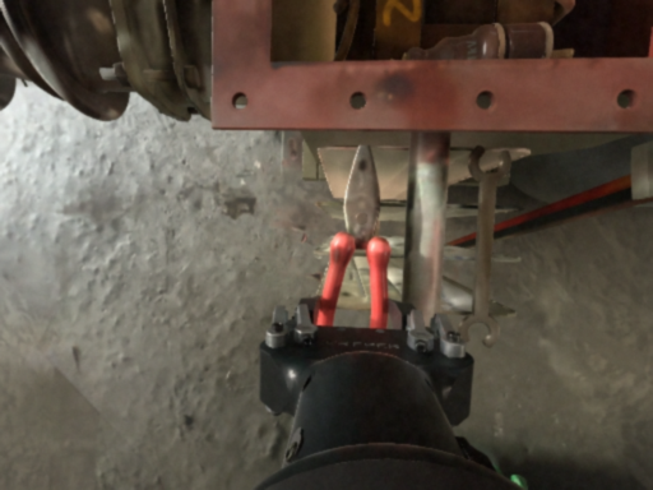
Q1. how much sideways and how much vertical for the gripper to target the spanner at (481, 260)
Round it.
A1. That's 12 centimeters to the right and 3 centimeters up.

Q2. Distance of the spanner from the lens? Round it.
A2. The depth is 24 centimeters.

